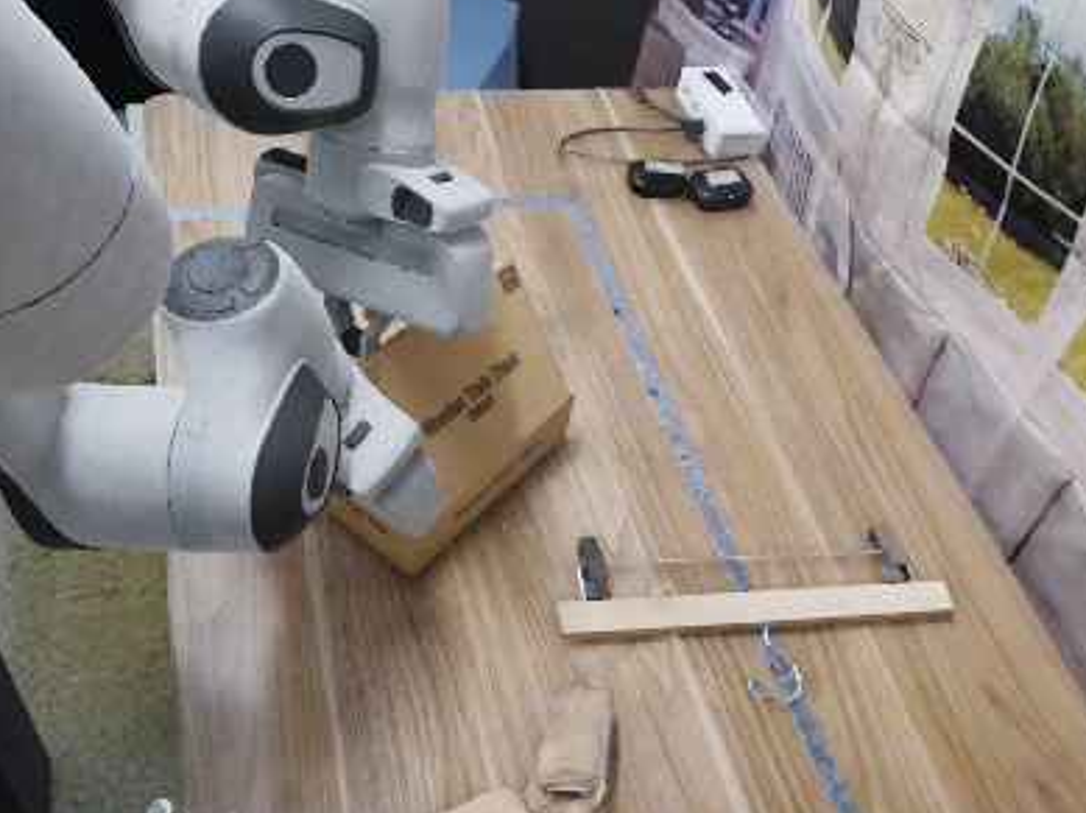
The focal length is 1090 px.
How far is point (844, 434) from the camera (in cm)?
108.9
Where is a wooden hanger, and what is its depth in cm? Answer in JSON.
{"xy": [710, 610], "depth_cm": 91.0}
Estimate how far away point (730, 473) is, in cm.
103.0
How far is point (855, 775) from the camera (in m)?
0.85
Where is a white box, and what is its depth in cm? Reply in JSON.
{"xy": [721, 115], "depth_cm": 135.2}
